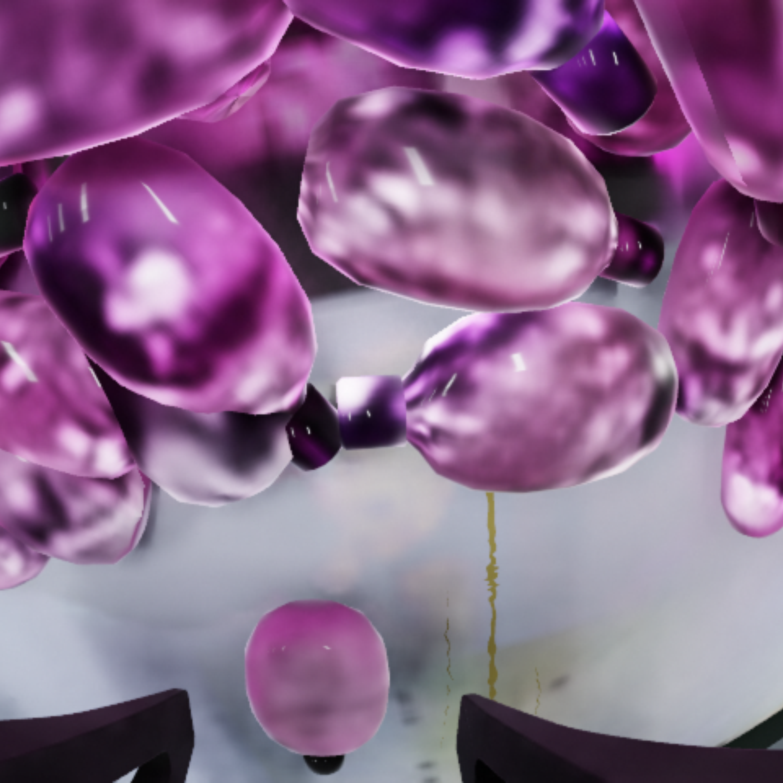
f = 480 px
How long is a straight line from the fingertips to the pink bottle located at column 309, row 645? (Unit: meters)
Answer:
About 0.025 m.
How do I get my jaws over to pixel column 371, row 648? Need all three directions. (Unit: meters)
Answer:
Right 0.011 m, up 0.003 m, forward 0.028 m.
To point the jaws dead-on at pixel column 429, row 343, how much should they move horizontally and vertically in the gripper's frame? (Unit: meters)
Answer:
Right 0.020 m, up 0.075 m.
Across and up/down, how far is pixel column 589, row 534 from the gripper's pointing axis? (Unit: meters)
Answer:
Right 0.072 m, up 0.028 m.
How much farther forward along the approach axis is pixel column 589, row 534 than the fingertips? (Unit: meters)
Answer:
About 0.038 m.
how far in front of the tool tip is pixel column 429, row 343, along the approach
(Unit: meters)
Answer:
About 0.008 m.
